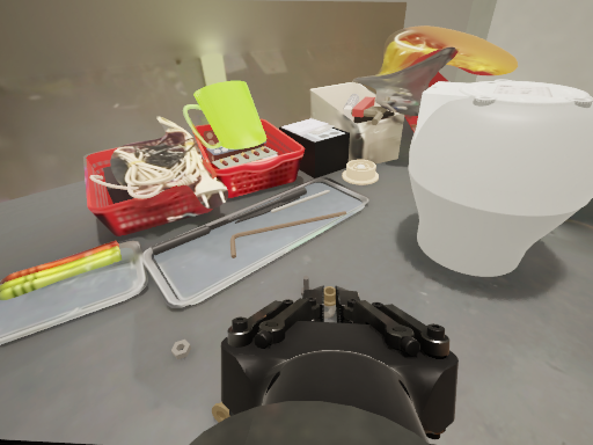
(1) For a 18 centimetres opening, is the green mug narrow enough?
(1) Yes
(2) No
Solution: 1
(2) How far are the rounded white container @ x=524, y=174 and the yellow-green screwdriver @ x=21, y=290 from each other?
(1) 22.8 centimetres
(2) 7.4 centimetres
(3) 13.0 centimetres
(4) 40.2 centimetres
Solution: 4
(3) how far away is the rounded white container @ x=524, y=174 from the camera in this shot
(1) 19.2 centimetres
(2) 31.7 centimetres
Solution: 1
(4) Which one's further back, the clear tray @ x=107, y=278 or the green mug?
(1) the clear tray
(2) the green mug
Solution: 2
